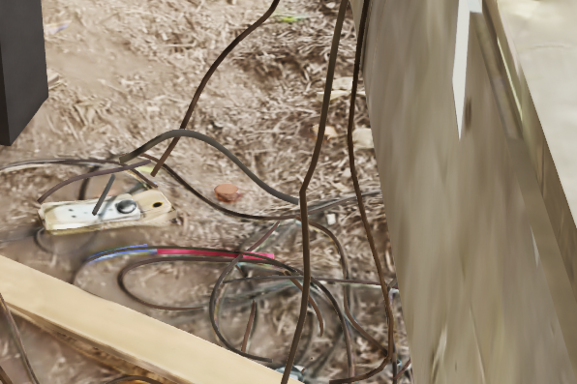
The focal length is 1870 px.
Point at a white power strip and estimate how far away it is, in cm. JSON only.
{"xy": [76, 217], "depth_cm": 241.8}
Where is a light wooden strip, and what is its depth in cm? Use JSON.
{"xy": [220, 382], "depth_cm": 212.8}
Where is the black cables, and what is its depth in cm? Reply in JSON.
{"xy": [259, 256], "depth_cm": 237.0}
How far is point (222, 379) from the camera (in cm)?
213.3
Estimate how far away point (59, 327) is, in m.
2.219
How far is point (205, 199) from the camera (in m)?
2.532
